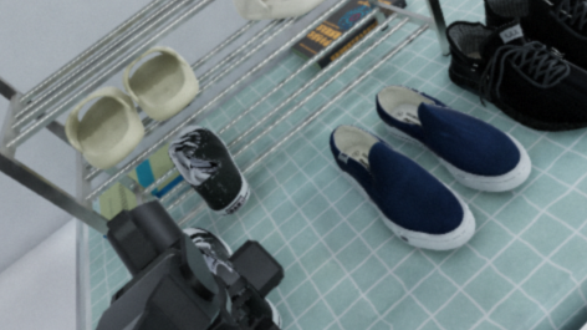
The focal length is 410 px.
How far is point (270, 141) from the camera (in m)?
0.85
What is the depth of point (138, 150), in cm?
100.5
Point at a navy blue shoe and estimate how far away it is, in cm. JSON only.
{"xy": [498, 161], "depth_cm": 52.4}
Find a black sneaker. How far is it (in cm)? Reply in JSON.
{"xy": [551, 100], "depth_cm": 54.9}
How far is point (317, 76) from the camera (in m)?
0.80
